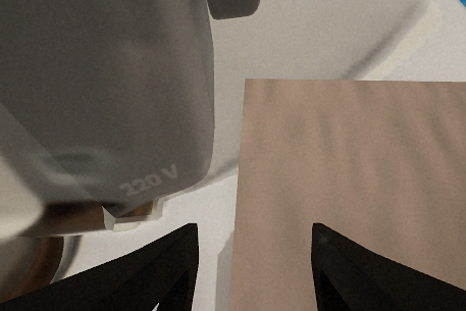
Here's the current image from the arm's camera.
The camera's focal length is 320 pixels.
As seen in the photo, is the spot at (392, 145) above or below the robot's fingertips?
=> Above
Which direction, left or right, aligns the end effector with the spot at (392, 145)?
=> Right
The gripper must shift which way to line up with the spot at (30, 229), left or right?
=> Left
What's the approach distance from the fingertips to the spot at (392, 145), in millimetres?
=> Approx. 44 mm
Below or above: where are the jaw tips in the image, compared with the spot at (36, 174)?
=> Below
